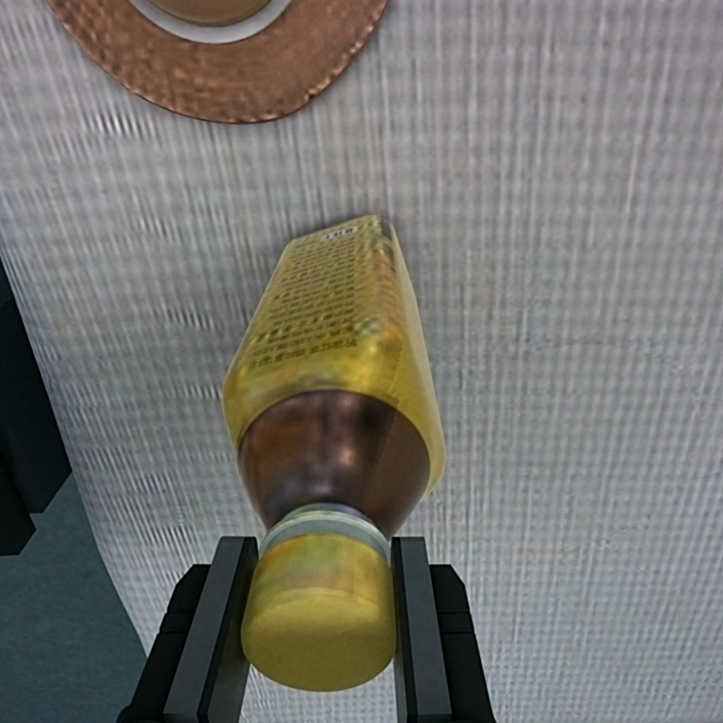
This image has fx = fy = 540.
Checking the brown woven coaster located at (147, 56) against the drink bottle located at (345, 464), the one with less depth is the drink bottle.
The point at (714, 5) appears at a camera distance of 24.2 cm.
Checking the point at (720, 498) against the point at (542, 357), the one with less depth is the point at (542, 357).
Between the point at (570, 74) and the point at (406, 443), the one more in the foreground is the point at (406, 443).
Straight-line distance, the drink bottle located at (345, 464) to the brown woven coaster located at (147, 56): 22.0 cm.
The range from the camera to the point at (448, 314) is 31.0 cm.
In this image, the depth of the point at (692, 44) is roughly 24.9 cm.
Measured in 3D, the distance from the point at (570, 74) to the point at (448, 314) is 13.1 cm.
